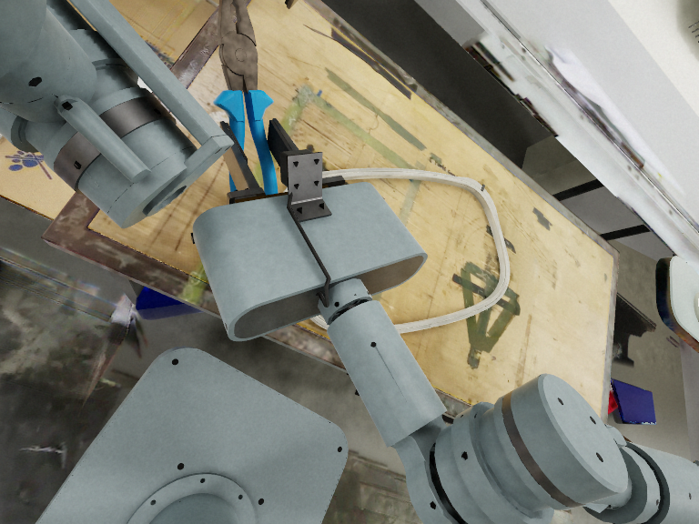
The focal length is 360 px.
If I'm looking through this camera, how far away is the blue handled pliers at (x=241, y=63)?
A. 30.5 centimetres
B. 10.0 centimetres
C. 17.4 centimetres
A
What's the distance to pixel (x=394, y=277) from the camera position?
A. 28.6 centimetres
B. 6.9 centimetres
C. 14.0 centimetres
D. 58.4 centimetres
A
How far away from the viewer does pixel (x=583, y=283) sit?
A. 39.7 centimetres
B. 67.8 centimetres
B
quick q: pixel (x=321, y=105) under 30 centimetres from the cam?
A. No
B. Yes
A
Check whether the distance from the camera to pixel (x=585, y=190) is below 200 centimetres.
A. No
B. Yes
B
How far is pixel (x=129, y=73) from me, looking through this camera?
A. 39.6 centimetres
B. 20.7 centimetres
B
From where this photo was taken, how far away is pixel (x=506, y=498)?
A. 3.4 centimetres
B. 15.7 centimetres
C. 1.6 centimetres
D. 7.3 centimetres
B
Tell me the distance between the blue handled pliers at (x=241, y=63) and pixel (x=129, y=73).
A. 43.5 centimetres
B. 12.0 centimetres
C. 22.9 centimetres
B
